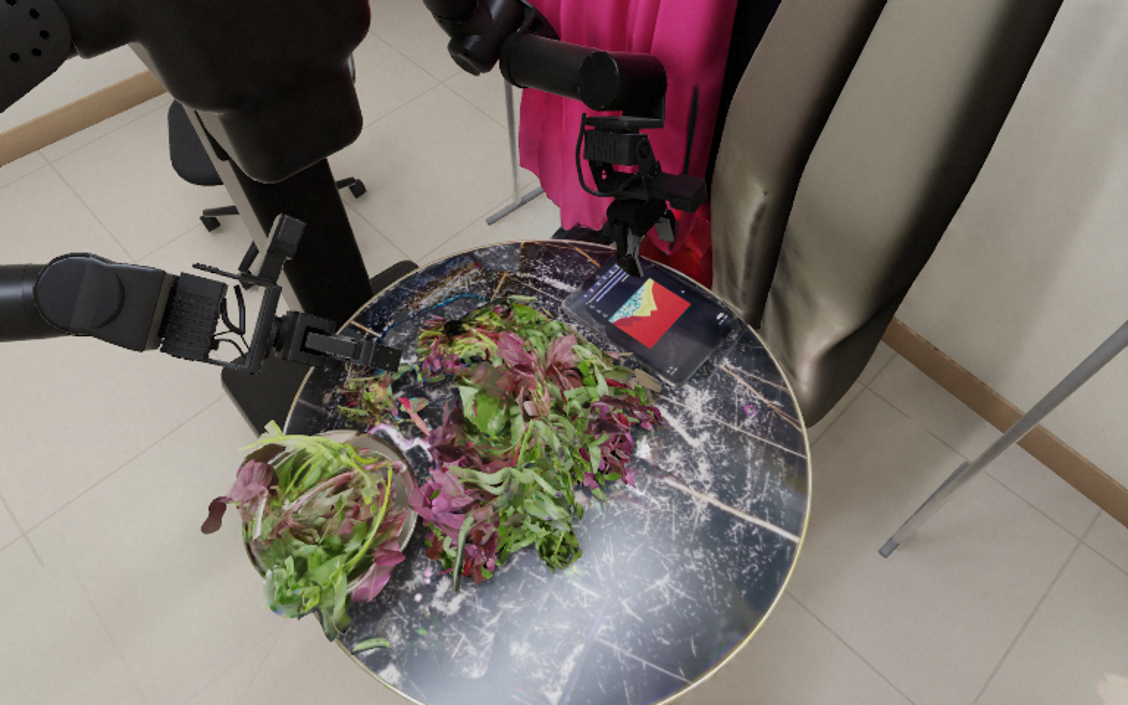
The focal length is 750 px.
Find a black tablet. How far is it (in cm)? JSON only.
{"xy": [670, 350], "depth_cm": 118.7}
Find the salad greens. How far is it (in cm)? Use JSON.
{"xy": [331, 566], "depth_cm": 94.7}
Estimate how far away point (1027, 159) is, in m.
1.504
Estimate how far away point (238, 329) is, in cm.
79.4
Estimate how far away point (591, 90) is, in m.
1.036
